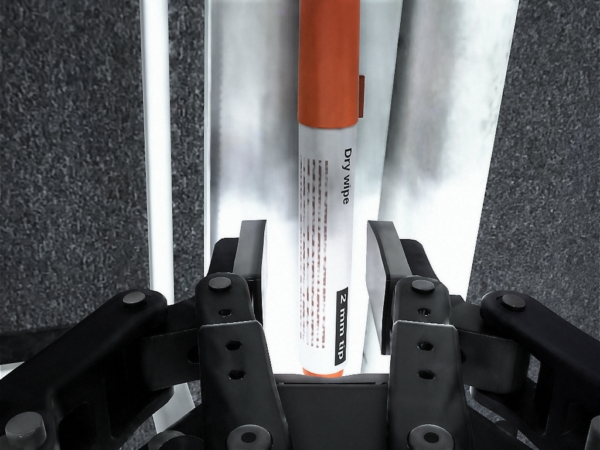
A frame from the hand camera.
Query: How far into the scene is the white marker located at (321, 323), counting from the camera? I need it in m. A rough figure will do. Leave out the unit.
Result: 0.21
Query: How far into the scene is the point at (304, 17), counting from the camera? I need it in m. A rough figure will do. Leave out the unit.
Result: 0.18
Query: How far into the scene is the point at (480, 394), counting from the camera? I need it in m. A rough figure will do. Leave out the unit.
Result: 0.14
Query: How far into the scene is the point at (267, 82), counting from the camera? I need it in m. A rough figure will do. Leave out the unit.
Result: 0.19
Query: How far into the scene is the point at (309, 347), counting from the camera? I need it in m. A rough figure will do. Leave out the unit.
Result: 0.22
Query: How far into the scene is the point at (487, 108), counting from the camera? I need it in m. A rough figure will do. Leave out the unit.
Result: 0.20
